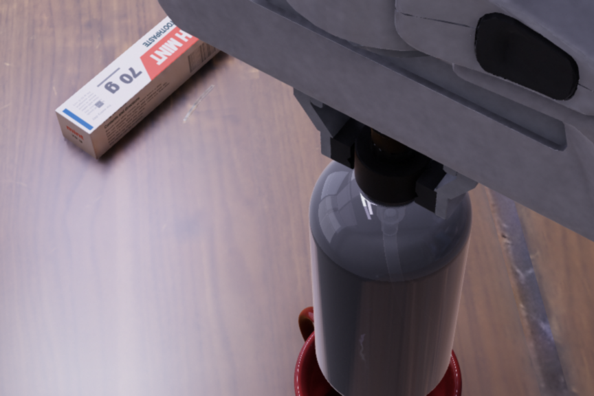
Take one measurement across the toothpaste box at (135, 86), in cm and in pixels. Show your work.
True size ≈ 4.4 cm
Edge pixels: (113, 61), (155, 108)
Apparent size = √((155 - 113)² + (108 - 61)²) = 63 px
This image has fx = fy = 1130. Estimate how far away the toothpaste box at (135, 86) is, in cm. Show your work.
Distance = focal length × true size / apparent size = 1130 × 4.4 / 63 = 78.9 cm
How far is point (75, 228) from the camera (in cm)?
75.7
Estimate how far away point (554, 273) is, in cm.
74.1
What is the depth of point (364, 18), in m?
0.325
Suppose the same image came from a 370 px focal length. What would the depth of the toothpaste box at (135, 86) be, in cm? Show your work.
Distance = focal length × true size / apparent size = 370 × 4.4 / 63 = 25.8 cm
